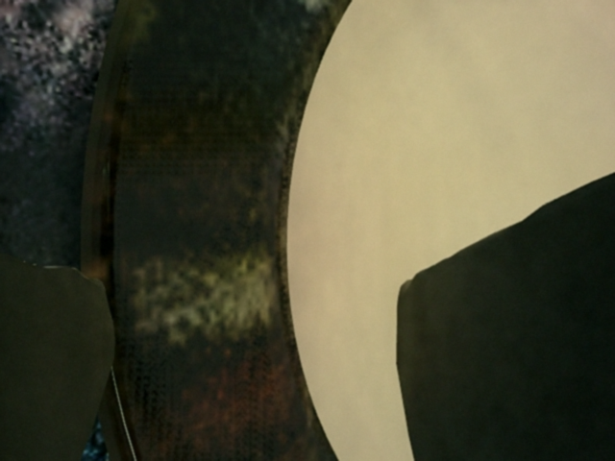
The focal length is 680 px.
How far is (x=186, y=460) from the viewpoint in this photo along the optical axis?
10.2 cm

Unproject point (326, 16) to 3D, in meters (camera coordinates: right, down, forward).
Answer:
(0.003, -0.038, 0.120)

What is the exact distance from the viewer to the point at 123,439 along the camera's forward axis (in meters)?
0.095

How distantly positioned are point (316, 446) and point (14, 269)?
0.258 ft

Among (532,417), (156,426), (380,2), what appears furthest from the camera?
(380,2)

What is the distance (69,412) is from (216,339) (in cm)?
3.8

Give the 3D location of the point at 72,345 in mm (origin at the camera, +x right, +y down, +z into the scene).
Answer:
(-24, 12, 70)

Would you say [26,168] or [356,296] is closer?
[26,168]

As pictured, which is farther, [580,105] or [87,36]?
[580,105]

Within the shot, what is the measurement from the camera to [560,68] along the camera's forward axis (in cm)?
16.9

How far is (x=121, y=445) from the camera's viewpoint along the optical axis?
0.095m

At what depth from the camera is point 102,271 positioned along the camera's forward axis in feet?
0.304

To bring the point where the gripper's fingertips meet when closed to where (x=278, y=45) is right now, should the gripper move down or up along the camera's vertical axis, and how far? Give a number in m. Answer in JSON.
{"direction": "up", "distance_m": 0.035}

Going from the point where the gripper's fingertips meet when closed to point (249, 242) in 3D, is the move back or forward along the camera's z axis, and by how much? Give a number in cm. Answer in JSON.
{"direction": "forward", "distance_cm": 3.4}

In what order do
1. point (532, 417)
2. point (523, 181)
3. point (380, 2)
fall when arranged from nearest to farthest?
point (532, 417), point (380, 2), point (523, 181)

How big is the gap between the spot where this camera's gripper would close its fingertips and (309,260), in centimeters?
5.0

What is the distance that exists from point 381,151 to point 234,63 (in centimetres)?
4.4

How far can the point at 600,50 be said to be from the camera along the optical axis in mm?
177

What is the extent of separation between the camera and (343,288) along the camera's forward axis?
5.31 inches

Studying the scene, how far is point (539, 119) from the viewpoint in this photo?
0.166m

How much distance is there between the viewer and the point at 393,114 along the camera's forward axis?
14.2cm

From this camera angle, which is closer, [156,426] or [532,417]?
[532,417]

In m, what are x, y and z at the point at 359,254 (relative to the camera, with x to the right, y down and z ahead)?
(0.011, 0.005, 0.138)

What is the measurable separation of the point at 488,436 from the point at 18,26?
9.9cm

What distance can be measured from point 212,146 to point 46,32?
35 millimetres

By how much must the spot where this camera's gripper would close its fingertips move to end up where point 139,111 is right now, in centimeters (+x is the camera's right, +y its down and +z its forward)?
(-1.7, -2.1, 1.8)
